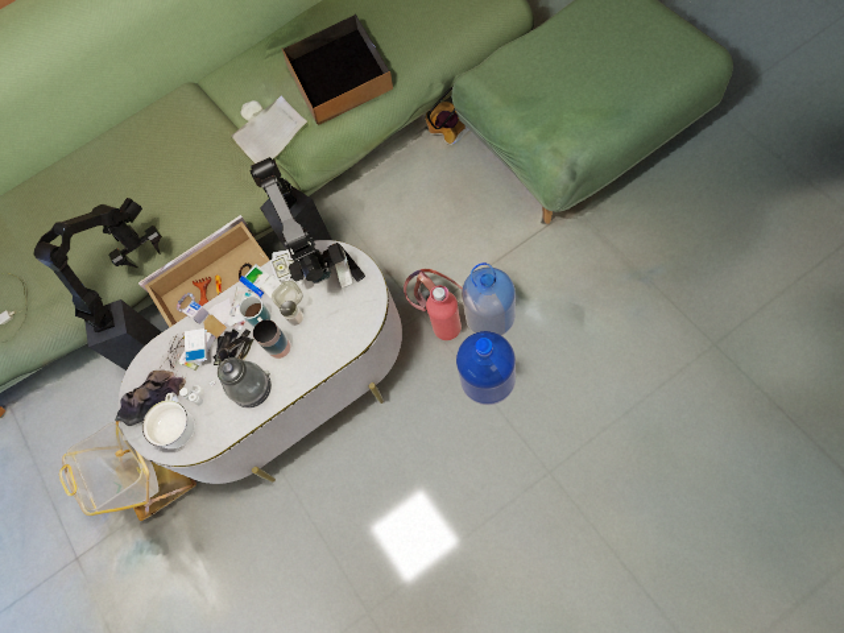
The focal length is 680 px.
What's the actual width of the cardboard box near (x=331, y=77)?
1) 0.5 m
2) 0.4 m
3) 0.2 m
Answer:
2
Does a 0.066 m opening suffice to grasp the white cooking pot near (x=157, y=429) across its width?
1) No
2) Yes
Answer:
1
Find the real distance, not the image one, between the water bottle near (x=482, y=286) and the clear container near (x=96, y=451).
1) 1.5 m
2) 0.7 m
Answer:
1
